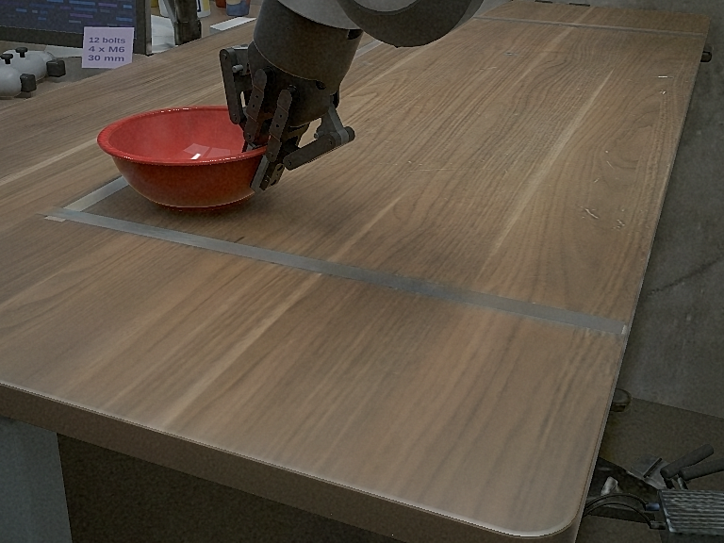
### Out of the bowl near <212, 178> and the white game controller near <24, 74>, which is closer in?
The bowl.

### Please tell me whether the point at <295, 87> or the point at <527, 381> is farther from the camera.
The point at <295, 87>.

### Taking depth into account, what's the distance between the point at <527, 381> and the bowl near <212, 178>?
About 30.8 cm.

### What's the camera's distance to the point at <482, 318>?
About 57.2 cm.

### Need depth of the point at <91, 502> from the camera.
About 165.8 cm.

### Depth-wise, the point at <561, 75> or the point at <181, 34>: which comes first?
The point at <561, 75>.

### Estimate the distance from the camera to the point at <330, 371>.
About 51.2 cm.

### Give the 3D distance separating the point at <295, 87> and the white game controller near <24, 74>.
About 75.6 cm.

